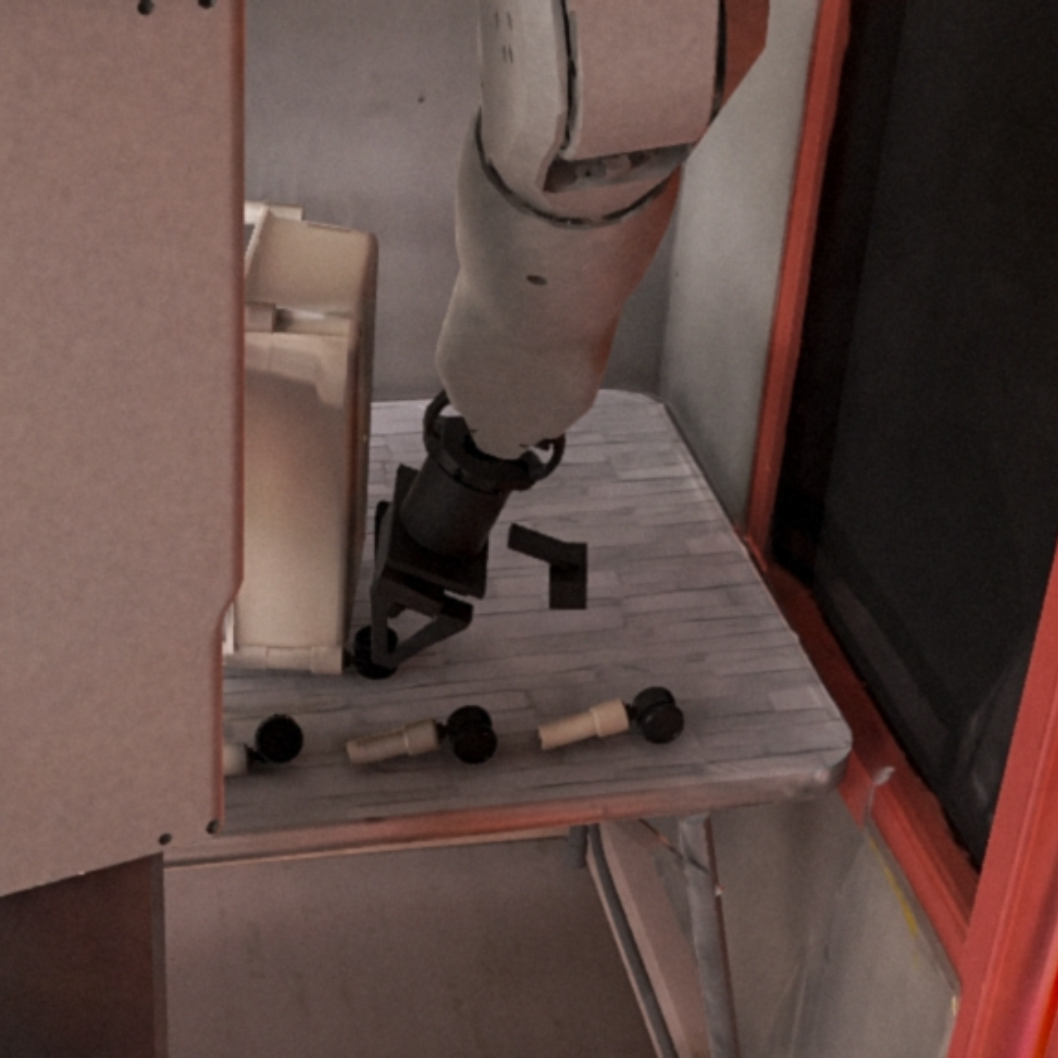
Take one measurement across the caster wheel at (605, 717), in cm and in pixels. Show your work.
Physical span ~ 8.1 cm
Opposite edges: (554, 720), (683, 714)
Span in pixels = sqrt((683 - 554)**2 + (720 - 714)**2) = 129 px
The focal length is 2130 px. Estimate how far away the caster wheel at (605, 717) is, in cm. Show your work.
Distance from the camera = focal length * physical span / span in pixels = 2130 * 8.1 / 129 = 133.7 cm
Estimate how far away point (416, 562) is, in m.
1.31
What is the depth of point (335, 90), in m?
1.61
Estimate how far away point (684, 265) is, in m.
1.72
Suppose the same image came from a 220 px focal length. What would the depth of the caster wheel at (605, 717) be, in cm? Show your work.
Distance from the camera = focal length * physical span / span in pixels = 220 * 8.1 / 129 = 13.8 cm
